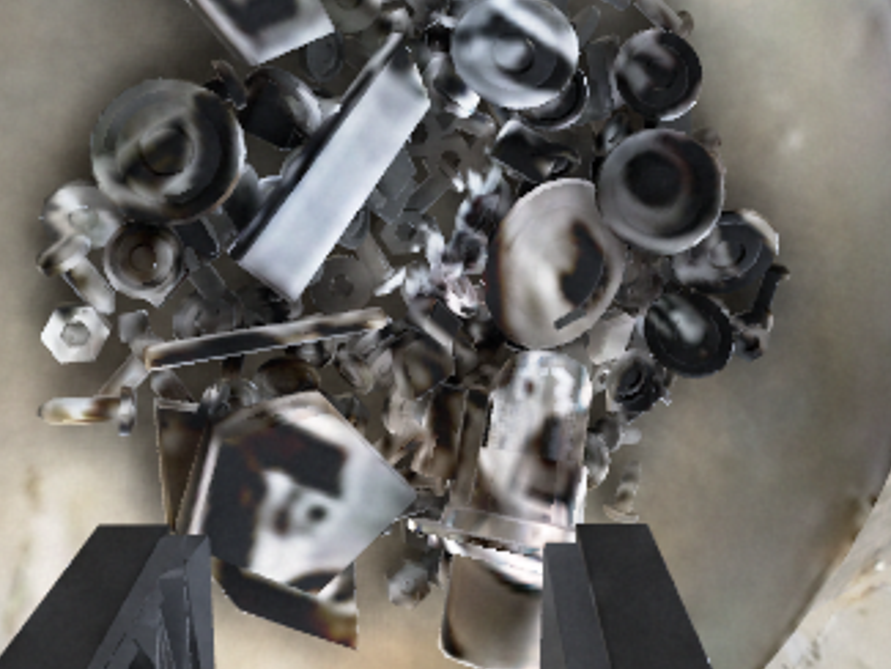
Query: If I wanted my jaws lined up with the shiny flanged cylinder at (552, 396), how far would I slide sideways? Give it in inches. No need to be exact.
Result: My estimate is 1 inch to the right.
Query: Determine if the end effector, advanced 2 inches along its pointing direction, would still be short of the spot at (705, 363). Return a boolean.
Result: True
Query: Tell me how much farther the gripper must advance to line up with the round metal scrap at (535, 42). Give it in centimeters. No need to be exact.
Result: Estimated 7 centimeters.
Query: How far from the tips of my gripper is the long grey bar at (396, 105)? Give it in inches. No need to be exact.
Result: 3 inches away.
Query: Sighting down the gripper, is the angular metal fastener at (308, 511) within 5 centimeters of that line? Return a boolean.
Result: True
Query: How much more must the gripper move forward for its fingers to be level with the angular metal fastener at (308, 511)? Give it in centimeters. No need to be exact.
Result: Roughly 5 centimeters.
